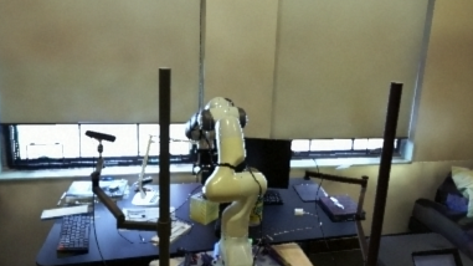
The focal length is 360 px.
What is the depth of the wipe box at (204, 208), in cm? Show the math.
Real size ≈ 15.1 cm
Edge pixels: (190, 208), (218, 208)
Apparent size = 218 − 190 = 28 px
Depth = focal length × real size ÷ apparent size = 360 × 15.1 ÷ 28 = 194.1 cm
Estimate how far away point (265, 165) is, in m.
2.230
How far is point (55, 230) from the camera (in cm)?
180.7
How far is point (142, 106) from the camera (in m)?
2.451
